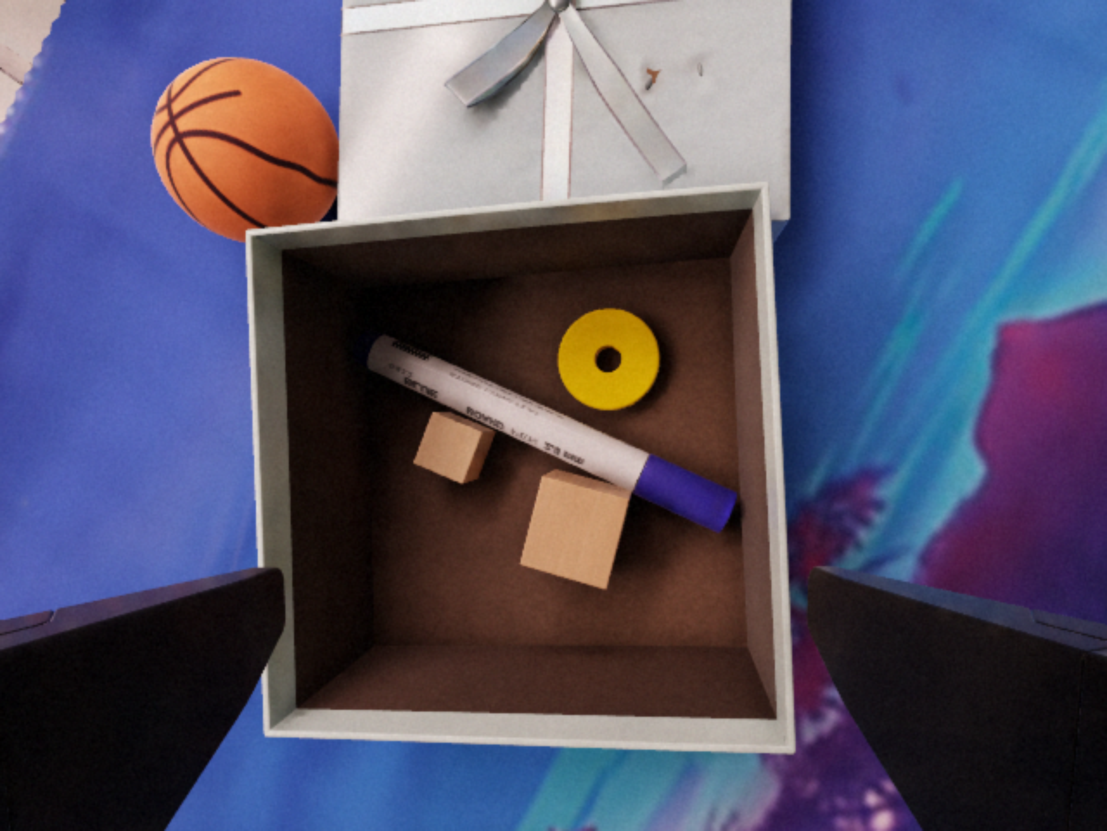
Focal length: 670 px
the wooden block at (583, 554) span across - 2.9 cm
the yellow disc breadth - 3.5 cm
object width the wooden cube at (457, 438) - 2.4 cm
